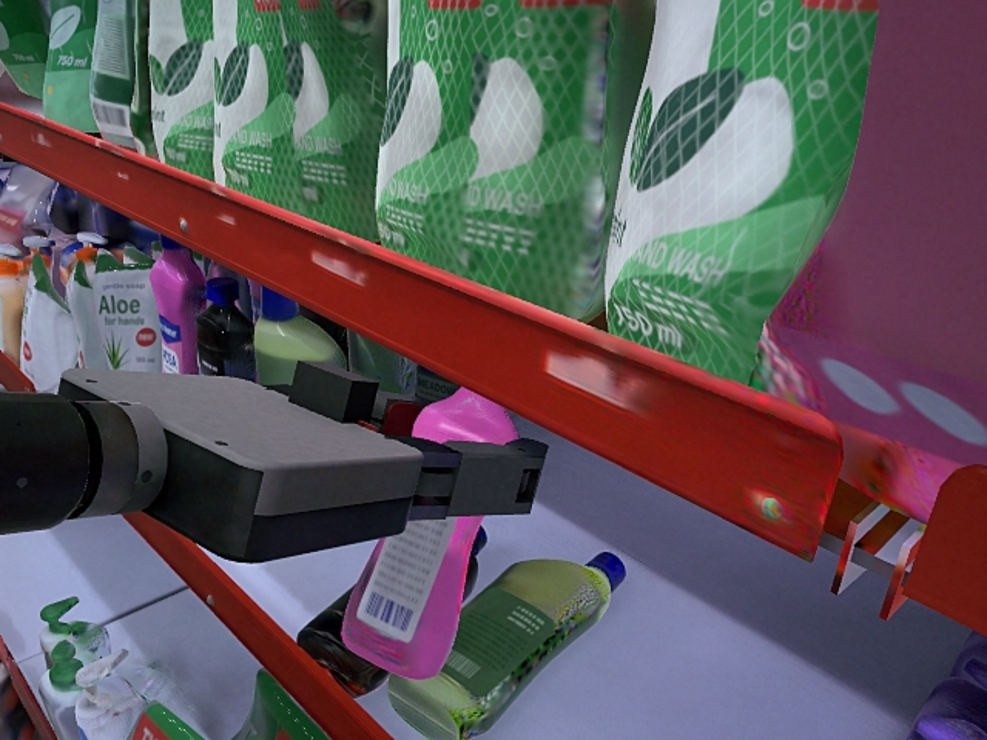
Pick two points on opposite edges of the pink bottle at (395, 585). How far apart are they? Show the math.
Physical size ≈ 7.2 cm
Endpoints: (359, 577), (460, 601)
Size in the image = √((460 − 359)² + (601 − 577)²) = 104 px
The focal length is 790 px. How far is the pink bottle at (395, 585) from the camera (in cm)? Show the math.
Depth = focal length × physical size / size in the image = 790 × 7.2 / 104 = 54.7 cm
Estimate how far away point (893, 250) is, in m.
0.22
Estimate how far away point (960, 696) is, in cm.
43.9
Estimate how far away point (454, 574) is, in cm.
52.2
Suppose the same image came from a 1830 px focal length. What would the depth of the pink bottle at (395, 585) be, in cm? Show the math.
Depth = focal length × physical size / size in the image = 1830 × 7.2 / 104 = 126.7 cm
